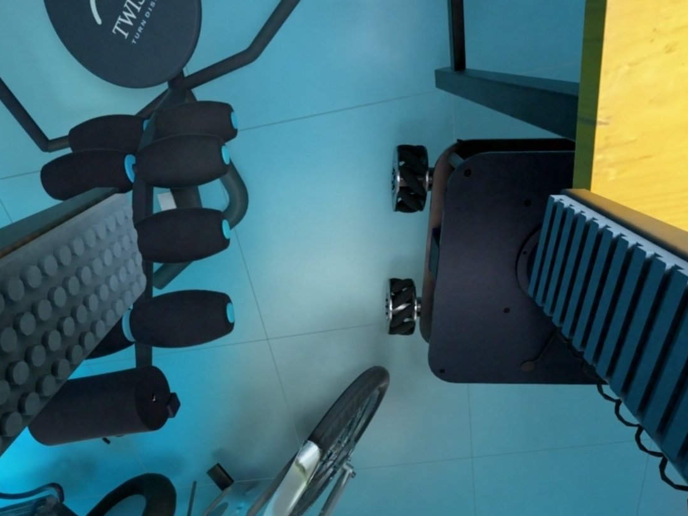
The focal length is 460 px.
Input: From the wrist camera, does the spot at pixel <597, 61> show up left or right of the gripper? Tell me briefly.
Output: Right, no doubt.
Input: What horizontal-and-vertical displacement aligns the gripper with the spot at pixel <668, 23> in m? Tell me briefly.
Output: 0.170m right and 0.054m up should do it.
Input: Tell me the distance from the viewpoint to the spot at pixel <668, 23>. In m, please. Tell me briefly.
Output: Somewhere near 0.235m.
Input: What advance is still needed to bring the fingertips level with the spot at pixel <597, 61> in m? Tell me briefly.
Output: 0.175m from the fingertips.
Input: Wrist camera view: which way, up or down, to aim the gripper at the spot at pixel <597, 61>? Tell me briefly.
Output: Head up to aim at the spot at pixel <597, 61>.
